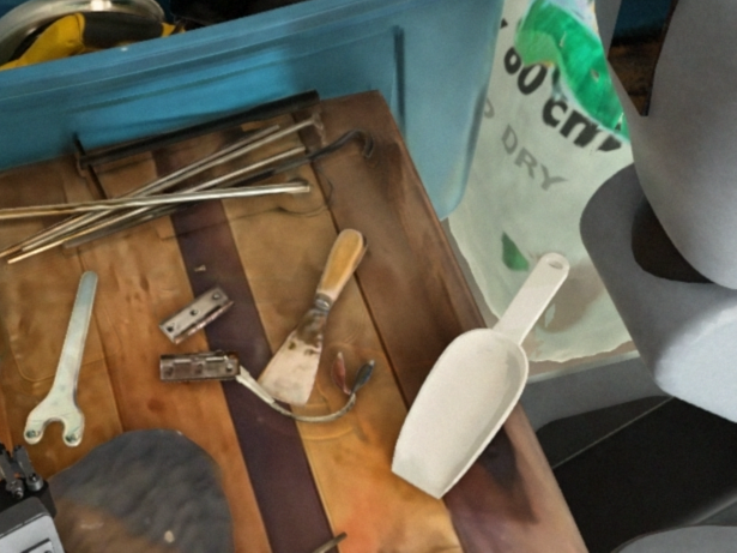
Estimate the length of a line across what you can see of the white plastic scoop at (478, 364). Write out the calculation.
Real size: about 7.0 cm
Edges: (449, 345), (521, 392)
Size in pixels = sqrt((521 - 449)^2 + (392 - 345)^2) = 86 px
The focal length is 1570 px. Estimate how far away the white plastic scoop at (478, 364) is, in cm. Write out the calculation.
Distance = focal length * real size / size in pixels = 1570 * 7.0 / 86 = 127.8 cm
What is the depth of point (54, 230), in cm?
139.1
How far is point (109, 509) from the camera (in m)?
1.185
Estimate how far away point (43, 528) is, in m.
0.891
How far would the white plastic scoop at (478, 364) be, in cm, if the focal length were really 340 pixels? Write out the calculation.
Distance = focal length * real size / size in pixels = 340 * 7.0 / 86 = 27.7 cm
